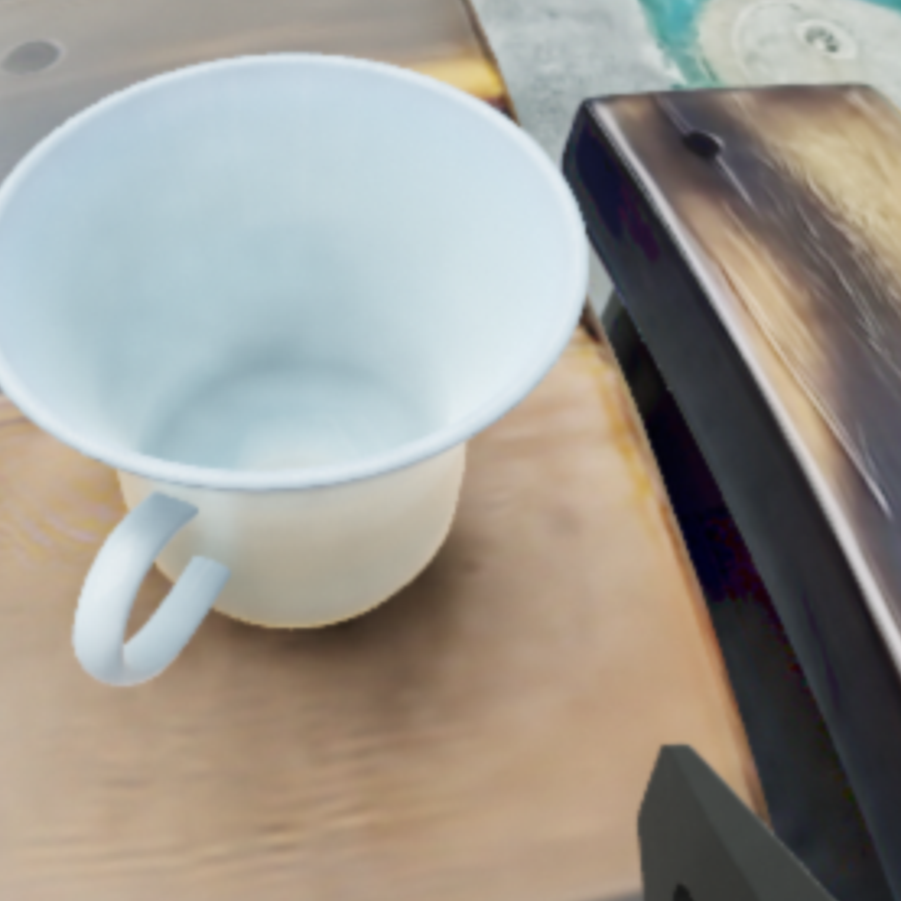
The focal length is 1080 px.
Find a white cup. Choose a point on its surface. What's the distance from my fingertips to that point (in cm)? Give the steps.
Where the fingertips would meet: pixel (250, 790), depth ≈ 11.6 cm
White cup: pixel (307, 450), depth ≈ 21.2 cm
Ahead = object depth - fingertip depth = 21.2 - 11.6 = 9.6 cm
Right of the fingertips ≈ 0.4 cm
Down from the fingertips ≈ -4.8 cm
Distance = √(ahead² + right² + down²) = √(9.6² + 0.4² + (-4.8)²) = 10.7 cm
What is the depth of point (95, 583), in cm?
13.3
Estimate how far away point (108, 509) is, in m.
0.21
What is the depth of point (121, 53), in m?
0.29
